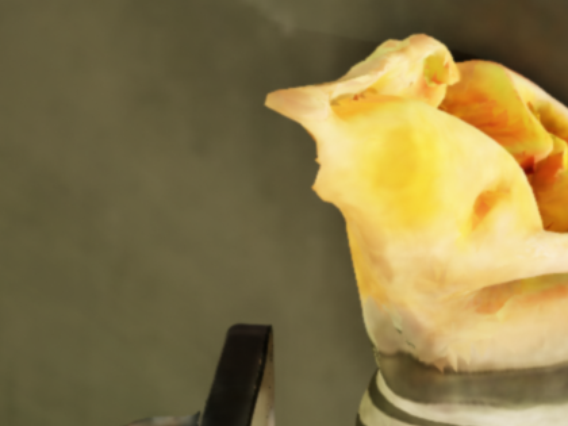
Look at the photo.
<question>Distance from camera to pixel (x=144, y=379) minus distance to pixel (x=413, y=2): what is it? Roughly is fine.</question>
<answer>Subtracting the depth of pixel (x=413, y=2) from that of pixel (x=144, y=379) gives 6 cm.</answer>
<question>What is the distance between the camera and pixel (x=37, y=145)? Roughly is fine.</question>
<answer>By my estimate, pixel (x=37, y=145) is 18 cm from the camera.</answer>
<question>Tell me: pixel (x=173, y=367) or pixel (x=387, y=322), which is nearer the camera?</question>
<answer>Checking pixel (x=173, y=367) against pixel (x=387, y=322), the one with less depth is pixel (x=387, y=322).</answer>
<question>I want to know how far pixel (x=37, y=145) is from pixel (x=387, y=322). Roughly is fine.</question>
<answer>The distance separating pixel (x=37, y=145) and pixel (x=387, y=322) is roughly 8 cm.</answer>
